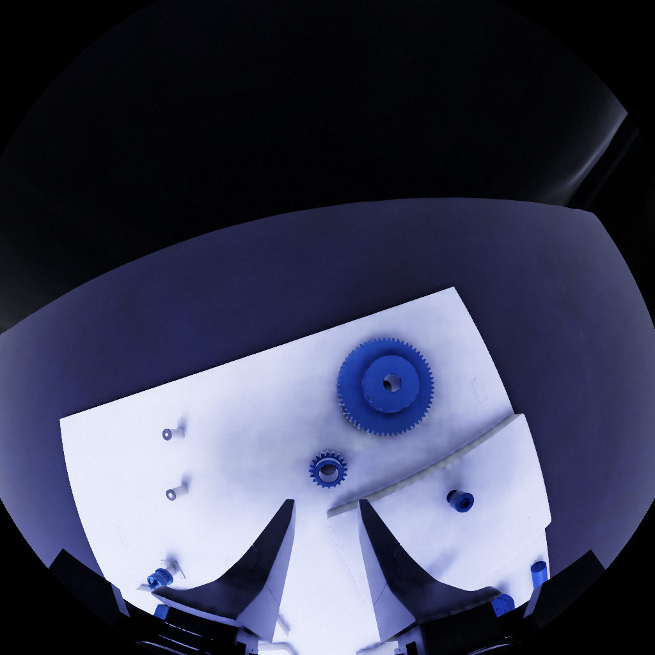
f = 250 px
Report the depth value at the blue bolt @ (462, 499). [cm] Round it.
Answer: 11 centimeters
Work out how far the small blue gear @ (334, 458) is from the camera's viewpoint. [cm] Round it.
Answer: 13 centimeters
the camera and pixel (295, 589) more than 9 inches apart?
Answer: Nope
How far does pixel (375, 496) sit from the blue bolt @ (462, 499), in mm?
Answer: 53 millimeters
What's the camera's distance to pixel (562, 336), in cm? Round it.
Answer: 18 centimeters
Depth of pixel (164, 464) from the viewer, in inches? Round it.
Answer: 5 inches
